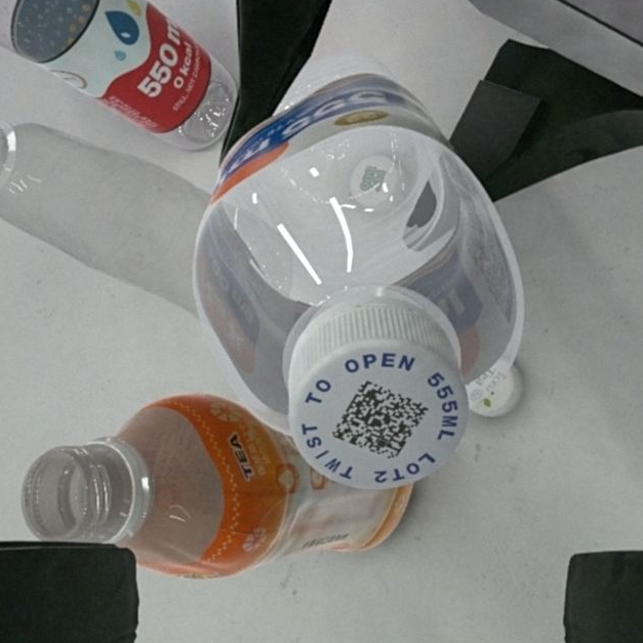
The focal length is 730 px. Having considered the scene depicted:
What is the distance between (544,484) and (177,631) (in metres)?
0.24

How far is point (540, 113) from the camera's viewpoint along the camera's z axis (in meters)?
0.21

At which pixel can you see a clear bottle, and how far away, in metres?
(282, 250), 0.138 metres

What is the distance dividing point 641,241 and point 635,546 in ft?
0.47

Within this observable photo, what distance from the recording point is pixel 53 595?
6.9 centimetres

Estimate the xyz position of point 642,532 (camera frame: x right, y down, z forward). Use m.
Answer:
(0.145, 0.095, 0.324)

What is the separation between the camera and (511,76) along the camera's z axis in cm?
23.8

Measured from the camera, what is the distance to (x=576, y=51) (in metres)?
0.11

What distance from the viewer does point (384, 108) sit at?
0.525 ft

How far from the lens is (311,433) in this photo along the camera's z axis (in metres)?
0.12

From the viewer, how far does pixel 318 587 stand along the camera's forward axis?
396 millimetres

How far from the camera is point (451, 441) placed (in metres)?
0.12

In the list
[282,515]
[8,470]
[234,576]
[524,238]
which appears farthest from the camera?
[8,470]

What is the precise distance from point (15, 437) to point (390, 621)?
309 mm

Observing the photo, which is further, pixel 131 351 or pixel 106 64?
pixel 131 351

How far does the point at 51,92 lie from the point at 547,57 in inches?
18.34

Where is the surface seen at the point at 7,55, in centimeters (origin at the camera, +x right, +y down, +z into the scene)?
(-25.9, -21.9, 61.6)

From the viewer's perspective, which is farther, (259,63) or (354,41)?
(354,41)
